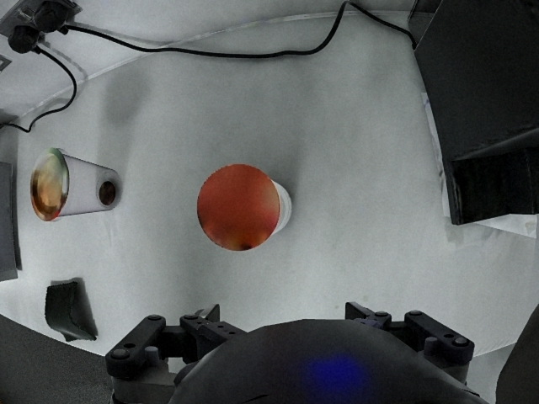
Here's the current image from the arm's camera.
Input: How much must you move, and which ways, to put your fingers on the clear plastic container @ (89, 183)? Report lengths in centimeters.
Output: left by 26.3, up by 12.3, forward by 12.6
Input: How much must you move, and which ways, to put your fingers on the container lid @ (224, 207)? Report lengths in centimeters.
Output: left by 4.9, up by 8.1, forward by 4.3
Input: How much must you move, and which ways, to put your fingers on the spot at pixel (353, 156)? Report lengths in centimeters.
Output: right by 10.2, up by 16.0, forward by 14.5
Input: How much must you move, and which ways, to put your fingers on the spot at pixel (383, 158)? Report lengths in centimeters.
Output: right by 14.4, up by 15.6, forward by 13.9
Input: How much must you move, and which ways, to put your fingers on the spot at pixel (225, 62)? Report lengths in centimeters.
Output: left by 7.9, up by 32.0, forward by 16.1
